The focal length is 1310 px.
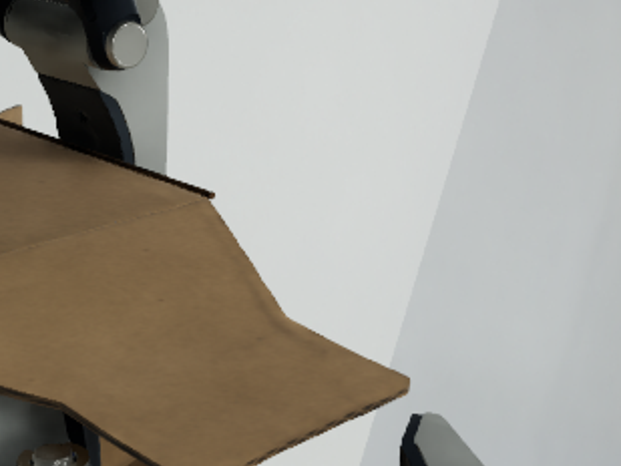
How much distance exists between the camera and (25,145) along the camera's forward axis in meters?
0.249

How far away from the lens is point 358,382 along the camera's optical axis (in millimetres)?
169

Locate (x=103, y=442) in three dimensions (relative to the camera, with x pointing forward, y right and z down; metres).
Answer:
(0.206, -0.033, 0.033)

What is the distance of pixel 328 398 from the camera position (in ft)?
0.540

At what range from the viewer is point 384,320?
2.249ft

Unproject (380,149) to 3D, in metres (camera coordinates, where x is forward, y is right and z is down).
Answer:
(0.679, 0.036, -0.043)

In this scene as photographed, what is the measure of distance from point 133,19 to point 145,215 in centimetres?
3.7

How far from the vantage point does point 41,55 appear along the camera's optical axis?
23.9cm

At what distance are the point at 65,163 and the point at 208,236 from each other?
0.144ft

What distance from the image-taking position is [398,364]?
2.064 m

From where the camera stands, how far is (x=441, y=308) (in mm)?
2171

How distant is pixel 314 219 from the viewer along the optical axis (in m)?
0.631

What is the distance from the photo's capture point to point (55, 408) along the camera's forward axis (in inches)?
6.35

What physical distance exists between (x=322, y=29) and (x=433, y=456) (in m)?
0.462

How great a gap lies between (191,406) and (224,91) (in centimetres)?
42.1

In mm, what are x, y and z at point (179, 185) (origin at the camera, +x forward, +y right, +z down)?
(228, -23, -8)
